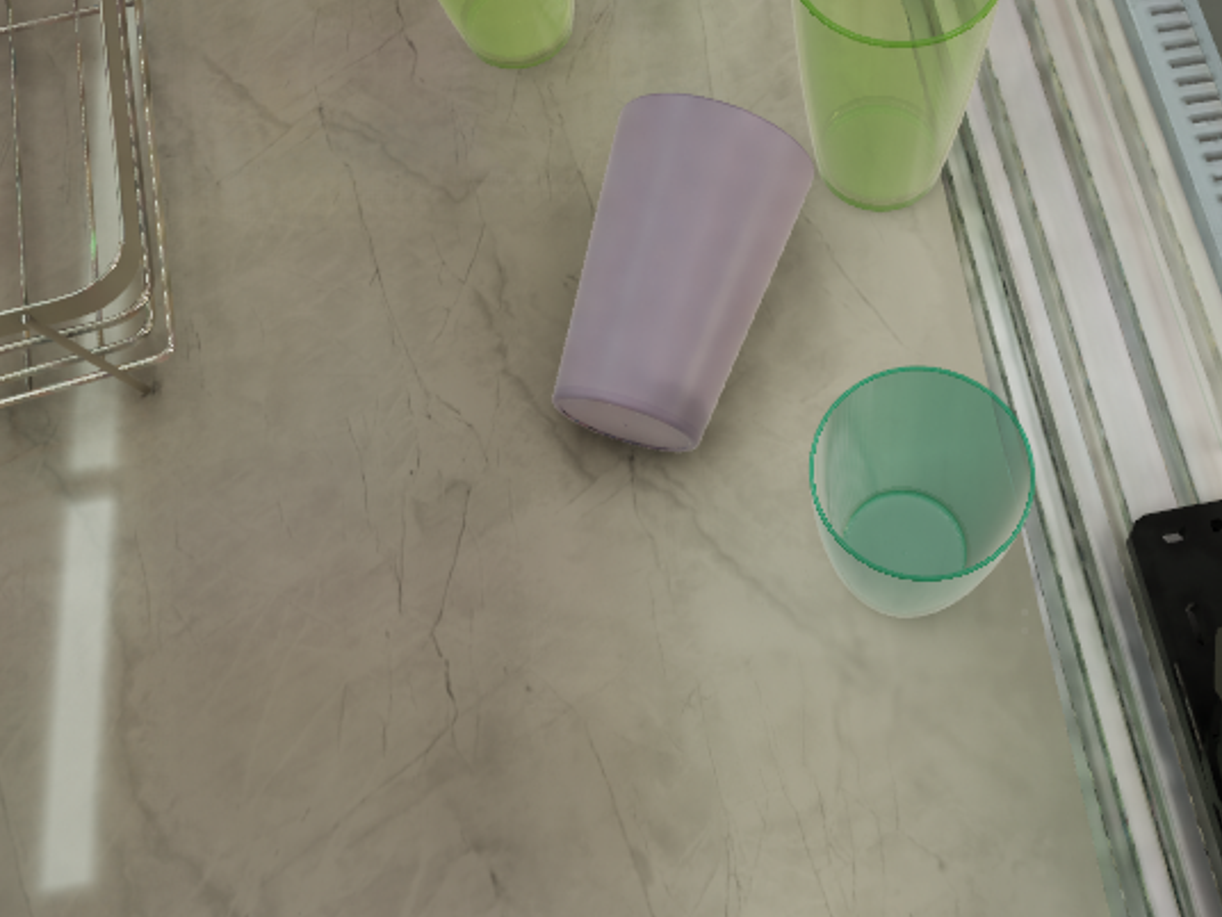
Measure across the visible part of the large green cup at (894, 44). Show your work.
Physical span ≈ 7.5 cm
Edge pixels: (796, 44), (987, 44)
Span in pixels = 987 - 796 = 191 px
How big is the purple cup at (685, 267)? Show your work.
Physical span ≈ 14.3 cm
Edge pixels: (641, 446), (727, 102)
Span in pixels = sqrt((727 - 641)^2 + (446 - 102)^2) = 355 px
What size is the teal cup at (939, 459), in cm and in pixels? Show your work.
Physical span ≈ 8.3 cm
Edge pixels: (832, 567), (1000, 399)
Span in pixels = sqrt((1000 - 832)^2 + (567 - 399)^2) = 238 px
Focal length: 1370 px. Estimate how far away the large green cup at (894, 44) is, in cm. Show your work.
Depth = focal length * physical span / span in pixels = 1370 * 7.5 / 191 = 53.8 cm
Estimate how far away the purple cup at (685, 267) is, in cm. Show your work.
Depth = focal length * physical span / span in pixels = 1370 * 14.3 / 355 = 55.2 cm
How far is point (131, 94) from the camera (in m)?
0.558
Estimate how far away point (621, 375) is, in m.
0.522
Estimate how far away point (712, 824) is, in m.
0.505
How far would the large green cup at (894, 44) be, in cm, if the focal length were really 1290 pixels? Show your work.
Depth = focal length * physical span / span in pixels = 1290 * 7.5 / 191 = 50.7 cm
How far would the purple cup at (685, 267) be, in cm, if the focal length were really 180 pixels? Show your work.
Depth = focal length * physical span / span in pixels = 180 * 14.3 / 355 = 7.3 cm
